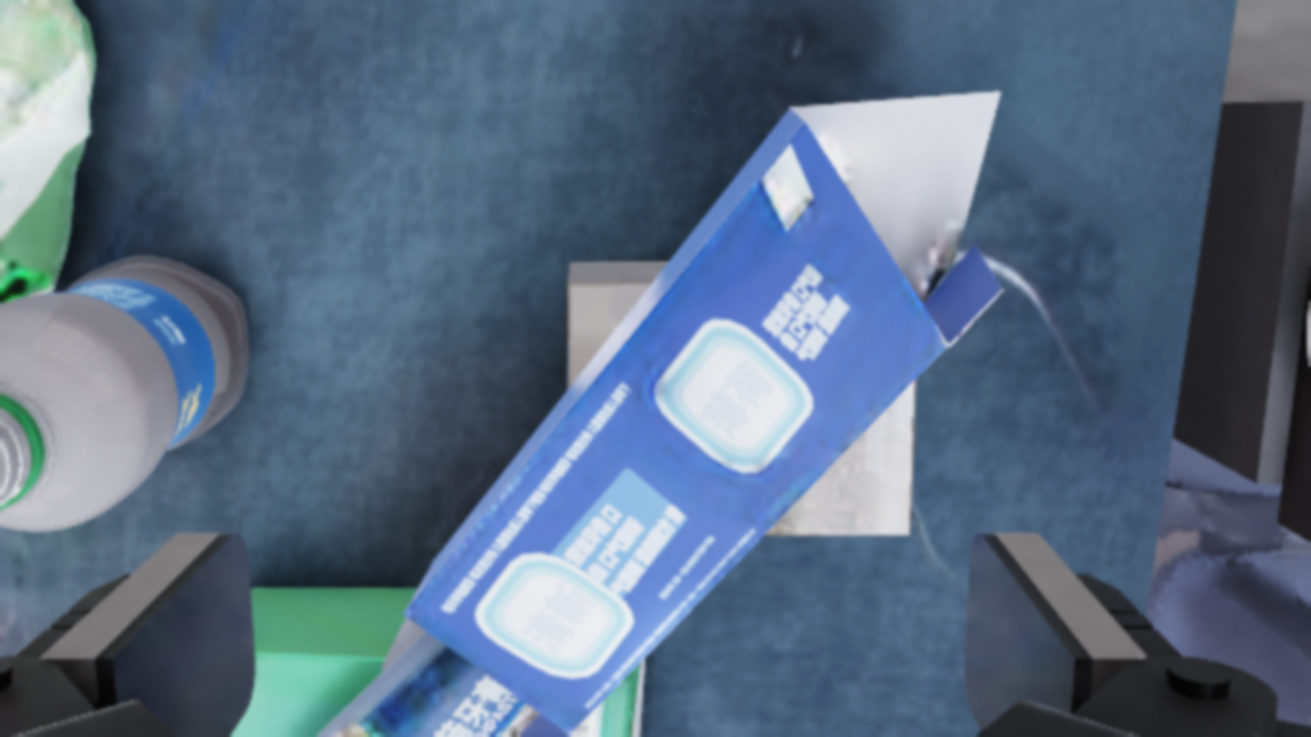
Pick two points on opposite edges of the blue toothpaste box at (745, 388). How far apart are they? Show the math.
Real size ≈ 21.8 cm
Edge pixels: (508, 690), (980, 92)
Size in pixels = √((980 − 508)² + (690 − 92)²) = 762 px
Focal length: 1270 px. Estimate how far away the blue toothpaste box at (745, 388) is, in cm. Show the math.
Distance = focal length × real size ÷ size in pixels = 1270 × 21.8 ÷ 762 = 36.3 cm
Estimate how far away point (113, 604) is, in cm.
12.5
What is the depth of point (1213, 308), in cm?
50.9
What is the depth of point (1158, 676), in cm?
10.7
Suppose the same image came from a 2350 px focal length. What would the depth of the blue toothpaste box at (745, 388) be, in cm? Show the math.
Distance = focal length × real size ÷ size in pixels = 2350 × 21.8 ÷ 762 = 67.2 cm
